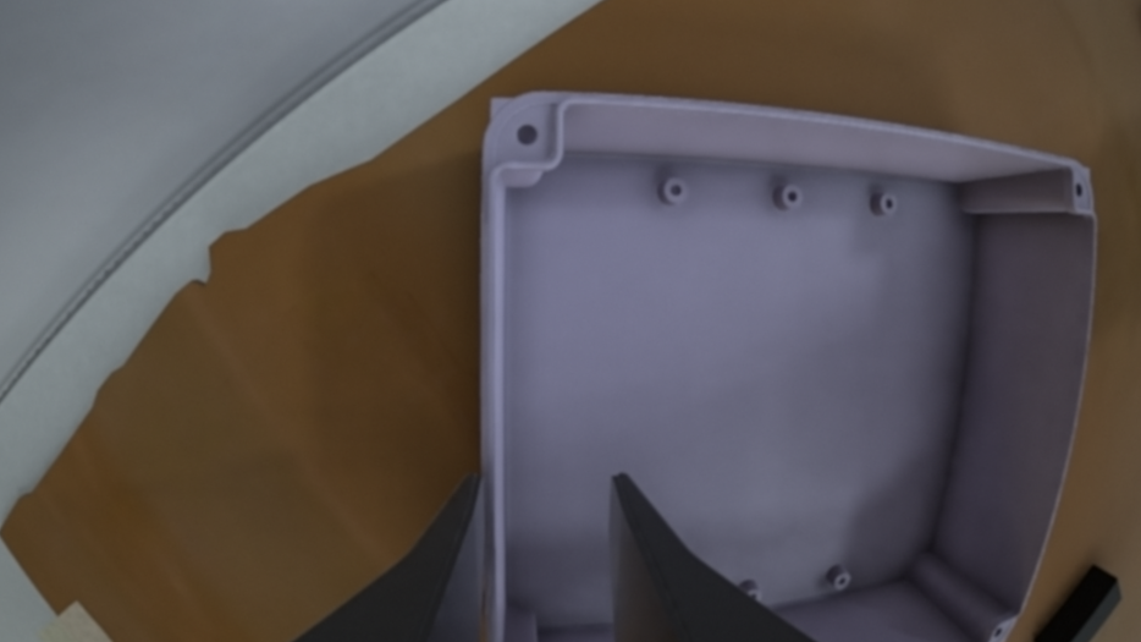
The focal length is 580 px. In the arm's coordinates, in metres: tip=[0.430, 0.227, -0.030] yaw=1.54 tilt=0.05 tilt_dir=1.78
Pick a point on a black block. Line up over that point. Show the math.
Black block: at (1075, 624)
Spot straight below the gripper: (534, 416)
Gap right in the picture ≈ 0.255 m
Gap up in the picture ≈ -0.129 m
Picture right, in the arm's axes = (cos(yaw), sin(yaw)) = (cos(1.54), sin(1.54)) = (0.031, 1.000)
Picture up, in the arm's axes = (-sin(yaw), cos(yaw)) = (-1.000, 0.031)
Move = gap right × picture right + gap up × picture up = 0.255 × (0.031, 1.000) + (-0.129) × (-1.000, 0.031) = (0.137, 0.251) m
New position = tip + move = (0.430, 0.227) + (0.137, 0.251) = (0.567, 0.478) m
Distance to move = √(0.137² + 0.251²) = 0.286 m
Already lined up (within 0.02 m)? 0.286 ≥ 0.02, so no
